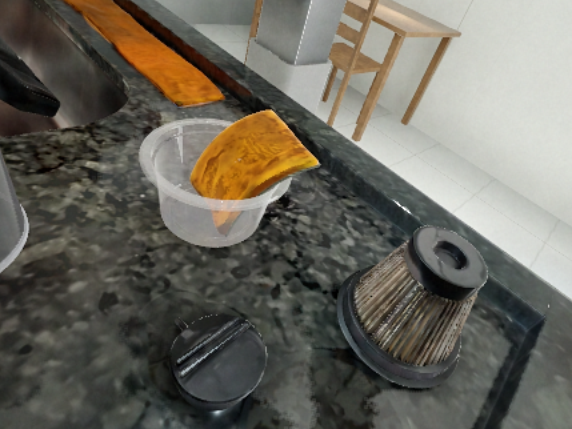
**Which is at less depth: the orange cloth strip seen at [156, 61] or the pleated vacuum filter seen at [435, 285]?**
the pleated vacuum filter

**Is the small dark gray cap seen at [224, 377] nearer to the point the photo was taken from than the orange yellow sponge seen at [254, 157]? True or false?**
true

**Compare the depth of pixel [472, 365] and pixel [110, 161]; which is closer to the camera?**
pixel [472, 365]

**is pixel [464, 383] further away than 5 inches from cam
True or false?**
true

